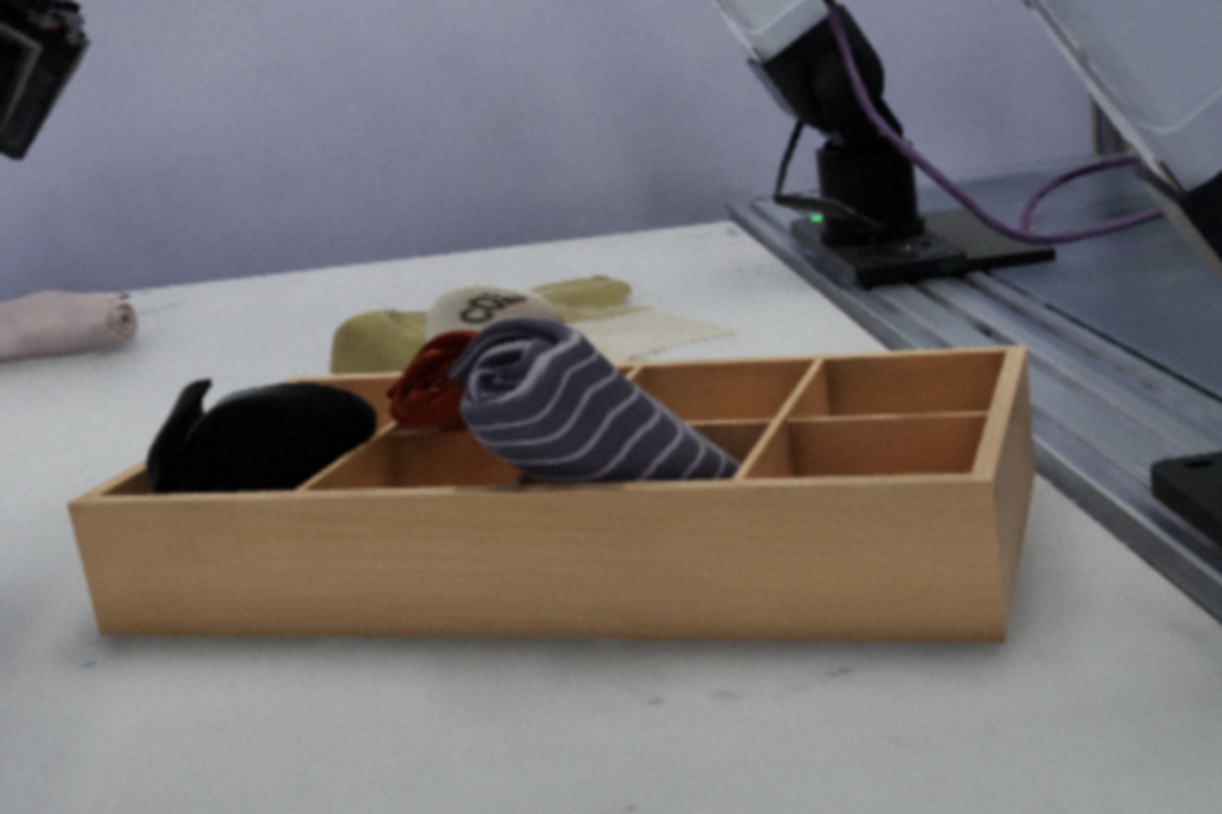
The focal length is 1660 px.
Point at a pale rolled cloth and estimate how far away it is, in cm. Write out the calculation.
Position in the image: (55, 315)
Endpoints: (63, 292), (70, 356)
Size in the image = sqrt((70 - 63)**2 + (356 - 292)**2) = 64 px
Physical size ~ 4.0 cm
Distance = focal length * physical size / size in the image = 1660 * 4.0 / 64 = 103.8 cm
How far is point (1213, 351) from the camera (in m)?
0.78
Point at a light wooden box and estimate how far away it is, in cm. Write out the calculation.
Position in the image: (875, 462)
Endpoints: (74, 533), (1031, 492)
Size in the image = sqrt((1031 - 74)**2 + (533 - 492)**2) = 958 px
Physical size ~ 31.6 cm
Distance = focal length * physical size / size in the image = 1660 * 31.6 / 958 = 54.8 cm
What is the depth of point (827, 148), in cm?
105.8
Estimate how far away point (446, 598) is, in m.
0.54
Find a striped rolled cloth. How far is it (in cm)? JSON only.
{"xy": [527, 420], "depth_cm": 50.8}
